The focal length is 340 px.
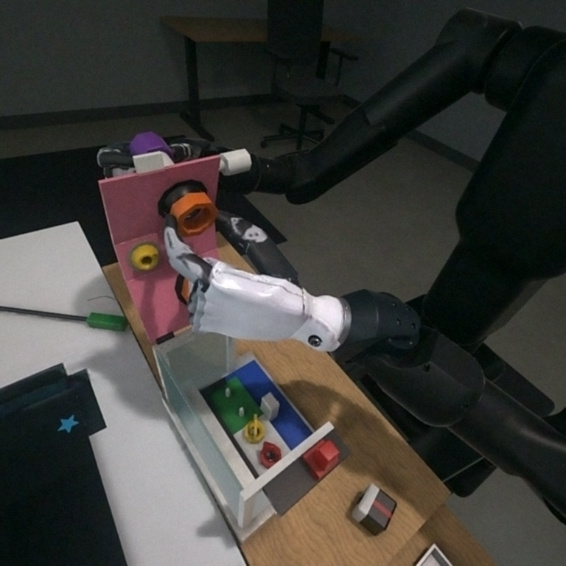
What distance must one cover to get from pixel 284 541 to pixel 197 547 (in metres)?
0.097

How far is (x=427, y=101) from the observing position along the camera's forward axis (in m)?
0.528

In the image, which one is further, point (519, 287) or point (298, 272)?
point (298, 272)

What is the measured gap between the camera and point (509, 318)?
0.635 metres

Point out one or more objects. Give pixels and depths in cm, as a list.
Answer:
- house-shaped box (149, 287): 36.0 cm
- hook (94, 317): 55.0 cm
- collar (184, 203): 29.8 cm
- yellow ring (252, 424): 44.4 cm

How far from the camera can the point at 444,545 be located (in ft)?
1.397

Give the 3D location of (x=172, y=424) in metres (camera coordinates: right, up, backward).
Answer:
(-0.150, -0.191, -0.465)

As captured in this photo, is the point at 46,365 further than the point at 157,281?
Yes

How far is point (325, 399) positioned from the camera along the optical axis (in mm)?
513

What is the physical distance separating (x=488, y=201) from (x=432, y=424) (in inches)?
12.61

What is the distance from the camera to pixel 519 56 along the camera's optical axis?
17.16 inches

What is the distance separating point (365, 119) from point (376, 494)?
21.59 inches

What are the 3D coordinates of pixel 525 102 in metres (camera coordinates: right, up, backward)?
(0.286, 0.214, -0.405)

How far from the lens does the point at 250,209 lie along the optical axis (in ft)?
7.130

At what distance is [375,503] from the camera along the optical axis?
0.390m

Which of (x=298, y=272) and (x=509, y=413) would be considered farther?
(x=298, y=272)

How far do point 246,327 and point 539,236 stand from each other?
390mm

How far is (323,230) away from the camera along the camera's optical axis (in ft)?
6.909
